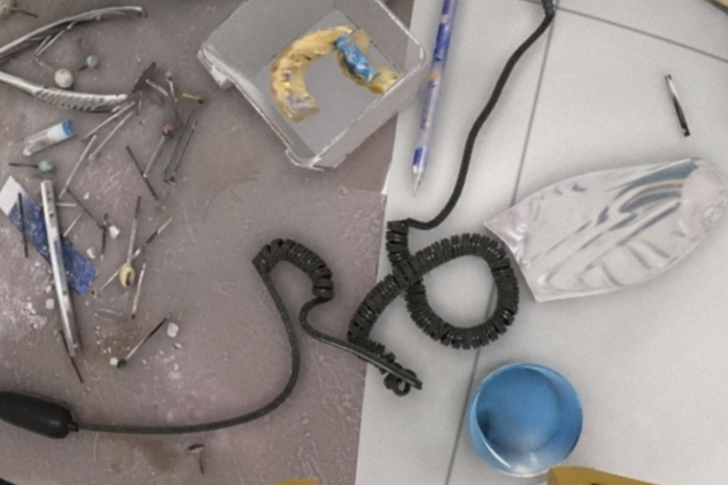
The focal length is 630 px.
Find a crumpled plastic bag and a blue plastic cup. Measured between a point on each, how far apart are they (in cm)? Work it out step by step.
Crumpled plastic bag: pixel (586, 214), depth ≈ 33.5 cm
Blue plastic cup: pixel (525, 431), depth ≈ 36.0 cm
Offset in the image plane ≈ 12.6 cm
Depth offset = 36.0 − 33.5 = 2.5 cm
Total distance = √(offset in the image plane² + depth offset²) = √(12.6² + 2.5²) = 12.8 cm
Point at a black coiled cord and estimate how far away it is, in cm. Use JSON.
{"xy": [382, 295], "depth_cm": 33.5}
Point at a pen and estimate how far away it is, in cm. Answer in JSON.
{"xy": [435, 76], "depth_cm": 34.3}
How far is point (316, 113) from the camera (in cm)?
34.7
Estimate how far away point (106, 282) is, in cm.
35.4
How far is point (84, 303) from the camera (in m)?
0.357
